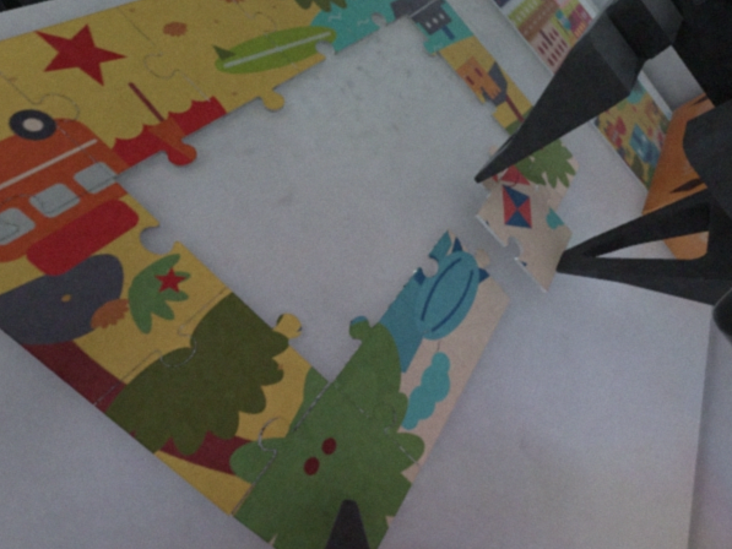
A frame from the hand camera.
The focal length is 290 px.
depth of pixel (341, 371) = 12.2 cm.
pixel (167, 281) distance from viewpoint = 10.3 cm.
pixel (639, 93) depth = 33.8 cm.
